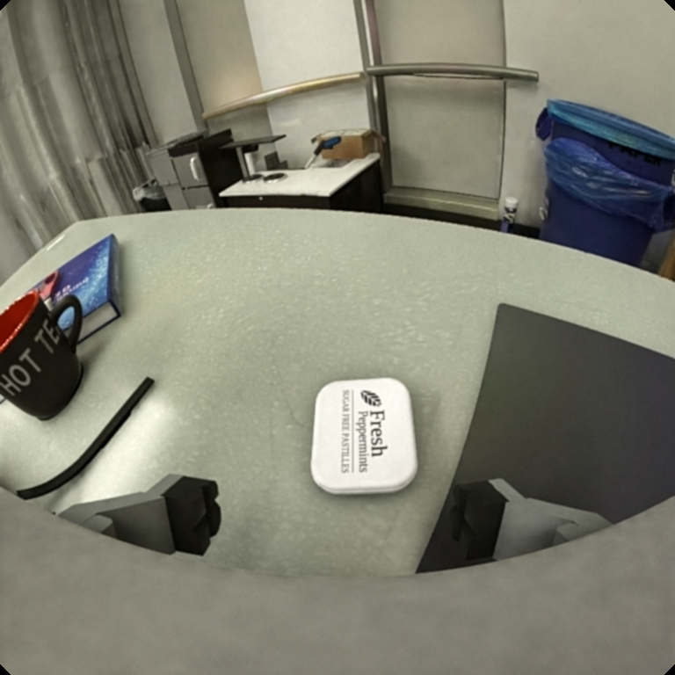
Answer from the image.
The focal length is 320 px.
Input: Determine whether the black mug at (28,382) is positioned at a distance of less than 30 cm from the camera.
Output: Yes.
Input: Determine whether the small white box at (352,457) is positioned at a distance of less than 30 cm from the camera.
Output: Yes.
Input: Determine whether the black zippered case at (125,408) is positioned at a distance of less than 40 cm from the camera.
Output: Yes.
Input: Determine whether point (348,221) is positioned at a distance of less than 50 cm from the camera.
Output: Yes.
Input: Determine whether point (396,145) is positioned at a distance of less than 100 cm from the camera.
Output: No.
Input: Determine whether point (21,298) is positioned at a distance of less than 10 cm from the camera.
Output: No.
